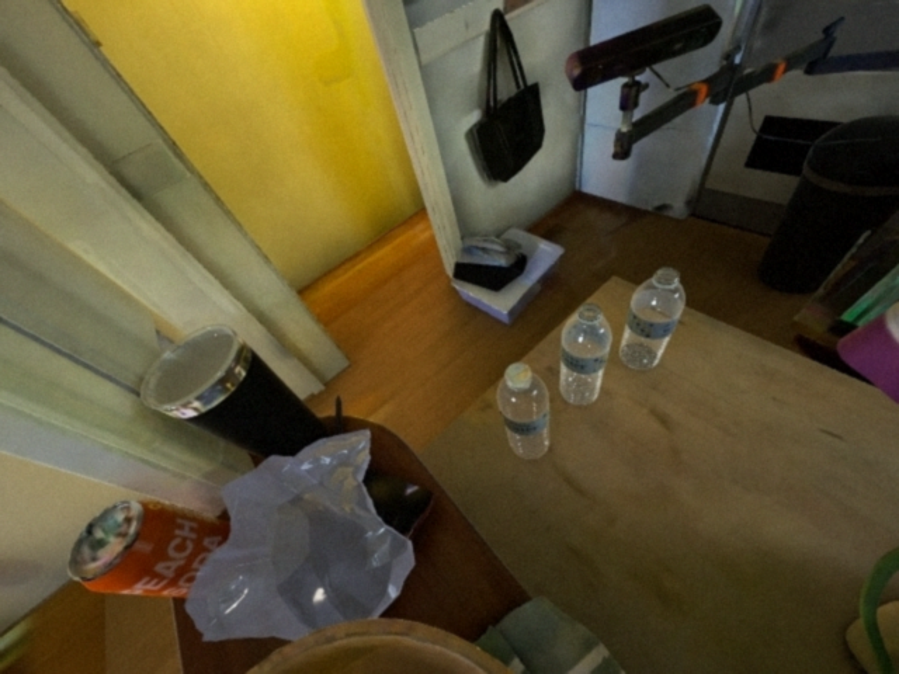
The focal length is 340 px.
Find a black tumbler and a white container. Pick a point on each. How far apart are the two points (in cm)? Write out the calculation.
Black tumbler: at (257, 416), depth ≈ 32.3 cm
White container: at (528, 260), depth ≈ 188.4 cm
Difference in the image plane ≈ 79.7 cm
Depth difference = 188.4 − 32.3 = 156.1 cm
Total distance = √(difference in the image plane² + depth difference²) = √(79.7² + 156.1²) = 175.3 cm
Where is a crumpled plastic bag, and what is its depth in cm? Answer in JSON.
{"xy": [288, 544], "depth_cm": 28.3}
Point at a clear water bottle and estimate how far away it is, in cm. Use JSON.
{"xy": [582, 367], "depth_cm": 45.1}
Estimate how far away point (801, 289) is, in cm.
150.9
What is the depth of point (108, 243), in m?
1.041
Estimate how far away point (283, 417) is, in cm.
35.0
